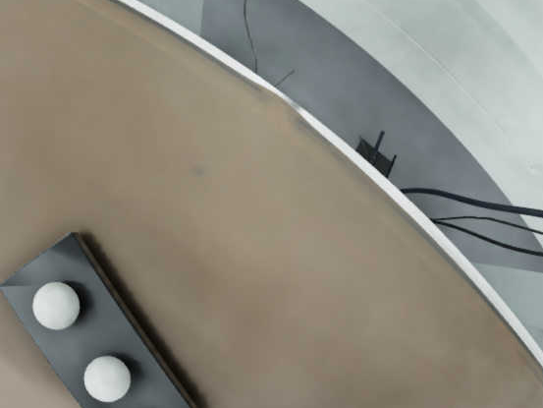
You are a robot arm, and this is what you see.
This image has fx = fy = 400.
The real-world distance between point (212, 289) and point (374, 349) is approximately 3.5 inches.
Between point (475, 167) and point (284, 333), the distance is 43.9 inches.
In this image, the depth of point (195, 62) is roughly 7.0 inches.
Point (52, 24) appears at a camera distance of 6.4 inches.
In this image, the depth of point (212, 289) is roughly 6.8 inches.
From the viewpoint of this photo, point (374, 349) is 7.4 inches away.
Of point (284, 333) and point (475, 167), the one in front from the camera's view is point (284, 333).
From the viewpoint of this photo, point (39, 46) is 6.3 inches away.
